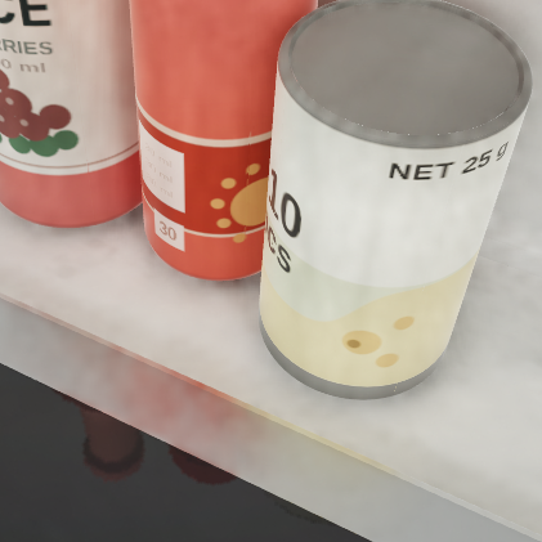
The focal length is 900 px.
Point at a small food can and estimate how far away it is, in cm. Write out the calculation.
Position in the image: (377, 193)
Edges: (270, 159), (485, 230)
Size in the image = sqrt((485 - 270)^2 + (230 - 159)^2) = 226 px
Actual size: about 2.7 cm
Depth = focal length * actual size / size in the image = 900 * 2.7 / 226 = 10.8 cm
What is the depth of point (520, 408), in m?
0.13
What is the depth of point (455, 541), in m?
0.11
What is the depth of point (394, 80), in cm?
10.2
